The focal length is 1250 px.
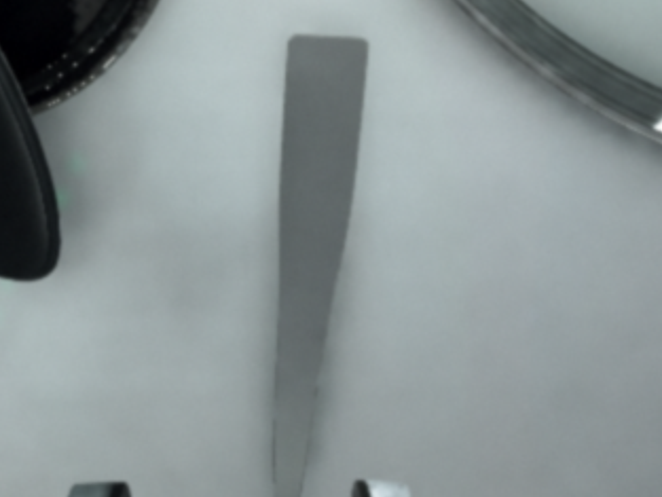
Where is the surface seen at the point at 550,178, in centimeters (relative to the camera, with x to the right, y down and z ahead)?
(4.4, -1.4, 25.4)

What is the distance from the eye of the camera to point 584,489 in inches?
11.26

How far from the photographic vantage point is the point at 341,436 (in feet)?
0.915

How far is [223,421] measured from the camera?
277 mm

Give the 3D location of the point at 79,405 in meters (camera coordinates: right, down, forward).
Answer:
(-0.055, 0.034, 0.274)

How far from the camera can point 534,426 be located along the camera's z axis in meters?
0.279

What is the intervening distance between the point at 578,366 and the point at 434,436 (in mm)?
35

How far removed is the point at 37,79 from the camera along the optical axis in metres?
0.238

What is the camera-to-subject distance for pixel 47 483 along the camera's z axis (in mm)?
283

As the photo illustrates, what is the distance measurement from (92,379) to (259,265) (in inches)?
1.80

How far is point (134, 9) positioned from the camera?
0.765 ft

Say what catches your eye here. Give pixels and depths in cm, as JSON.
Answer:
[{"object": "steel spoon", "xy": [307, 280], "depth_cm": 25.7}]

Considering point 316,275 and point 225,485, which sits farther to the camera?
point 225,485

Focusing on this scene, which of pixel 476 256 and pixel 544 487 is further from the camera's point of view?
pixel 544 487

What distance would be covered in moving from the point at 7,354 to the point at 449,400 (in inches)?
3.78

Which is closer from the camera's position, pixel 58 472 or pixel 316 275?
pixel 316 275

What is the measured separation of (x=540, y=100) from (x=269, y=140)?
5.4 centimetres

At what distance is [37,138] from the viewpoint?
0.646 feet
